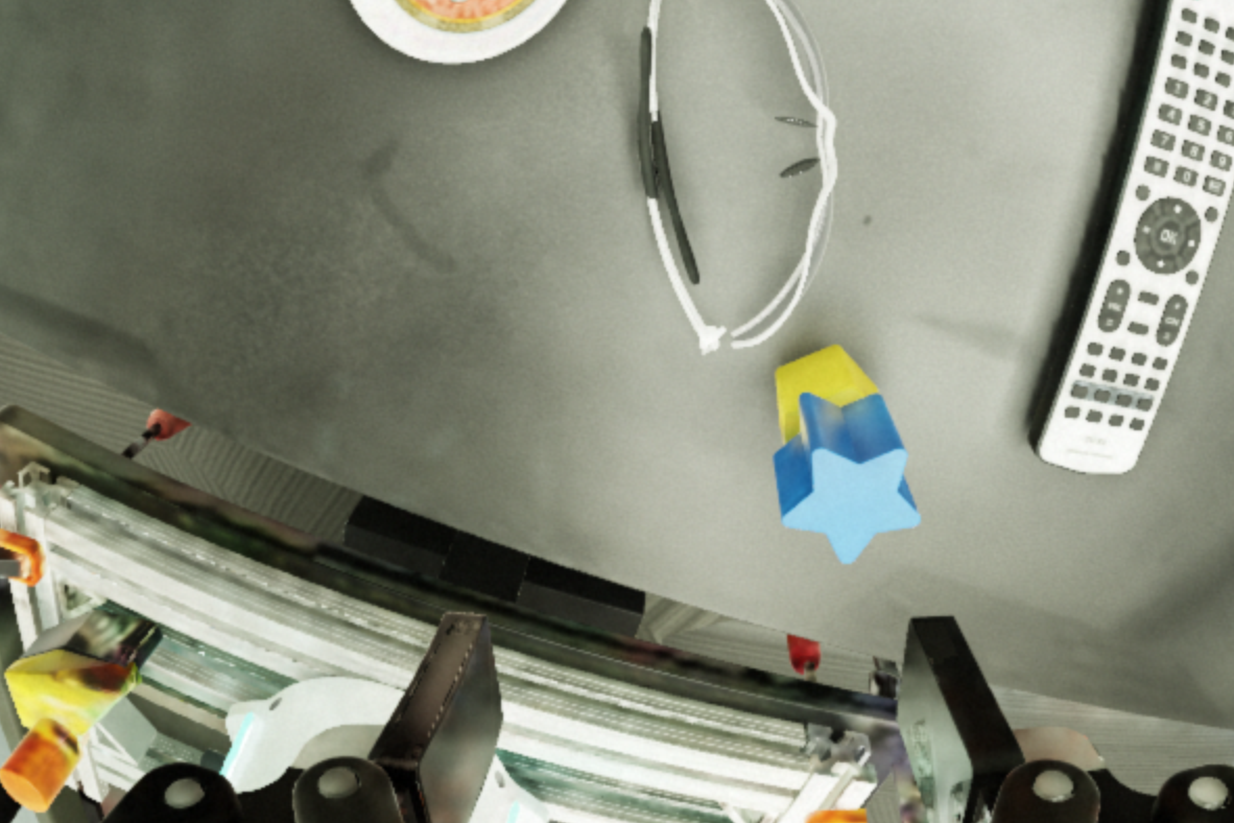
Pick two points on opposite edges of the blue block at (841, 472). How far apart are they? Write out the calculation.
Real size ≈ 5.2 cm
Edge pixels: (826, 399), (858, 553)
Size in pixels = √((858 - 826)² + (553 - 399)²) = 157 px
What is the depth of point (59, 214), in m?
0.288
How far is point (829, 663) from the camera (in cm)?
145.7
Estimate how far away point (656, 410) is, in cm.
32.2
